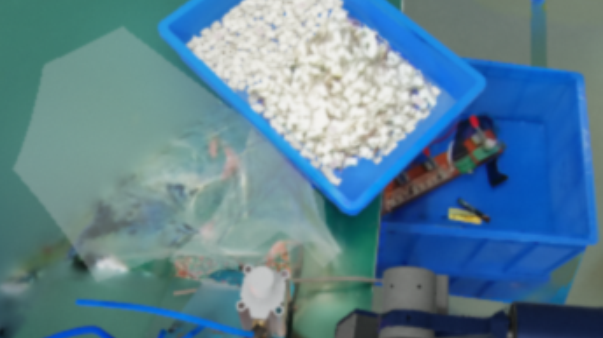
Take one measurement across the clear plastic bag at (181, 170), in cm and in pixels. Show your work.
True span ≈ 29.3 cm
Opposite edges: (85, 266), (238, 114)
Span in pixels = √((238 - 85)² + (266 - 114)²) = 216 px
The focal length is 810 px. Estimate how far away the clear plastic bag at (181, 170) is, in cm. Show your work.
Distance from the camera = focal length × true span / span in pixels = 810 × 29.3 / 216 = 109.9 cm
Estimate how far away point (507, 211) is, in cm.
177.3
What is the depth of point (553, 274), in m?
1.607
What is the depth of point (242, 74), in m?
1.276
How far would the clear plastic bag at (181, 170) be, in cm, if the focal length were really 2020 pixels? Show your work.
Distance from the camera = focal length × true span / span in pixels = 2020 × 29.3 / 216 = 274.0 cm
